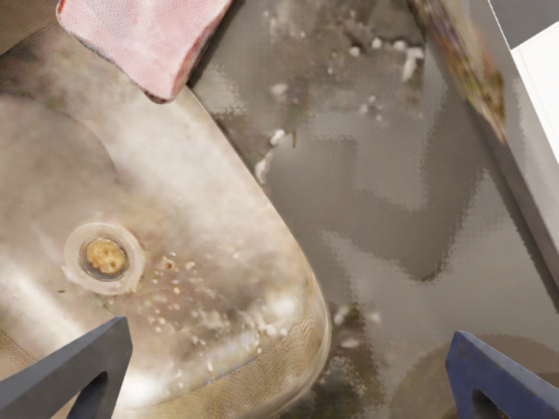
<question>How far back from the lens is the spot at (58, 99) in centimeters? Return JSON.</question>
<answer>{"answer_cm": 31.5}</answer>
<question>how far between the spot at (154, 308) and the spot at (144, 30)
Answer in centimeters. Return JSON.</question>
<answer>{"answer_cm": 29.1}</answer>
<question>Ranking the sink drain strainer at (109, 252) and the spot at (15, 50) by distance from the camera, which comes out farther? Return JSON.</question>
<answer>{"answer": "sink drain strainer at (109, 252)"}</answer>
<question>Give the depth of the spot at (98, 303) relative to the camera. Answer in centimeters. Return JSON.</question>
<answer>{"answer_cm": 38.1}</answer>
<question>is the spot at (272, 280) behind the spot at (144, 30) depth-wise
Return JSON.</question>
<answer>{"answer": true}</answer>
<question>Kindly provide the distance between the spot at (58, 99) and the sink drain strainer at (109, 252). Answer in centimeters. Return JSON.</question>
<answer>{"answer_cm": 15.6}</answer>
<question>Range to the spot at (3, 183) in centimeters? Return JSON.</question>
<answer>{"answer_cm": 34.3}</answer>
